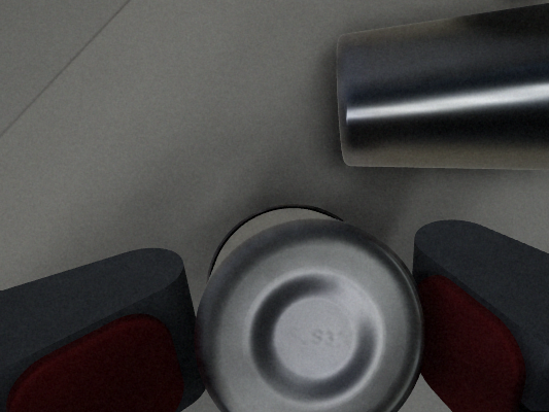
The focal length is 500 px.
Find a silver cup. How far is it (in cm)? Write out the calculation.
Location: (329, 341)
Edge pixels: (206, 282), (413, 386)
Apparent span = sqrt((413 - 206)^2 + (386 - 282)^2) = 232 px
Physical span: about 4.6 cm
Depth = focal length * physical span / apparent span = 500 * 4.6 / 232 = 9.9 cm
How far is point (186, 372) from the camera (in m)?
0.114
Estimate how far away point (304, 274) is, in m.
0.097
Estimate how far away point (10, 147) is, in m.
0.209
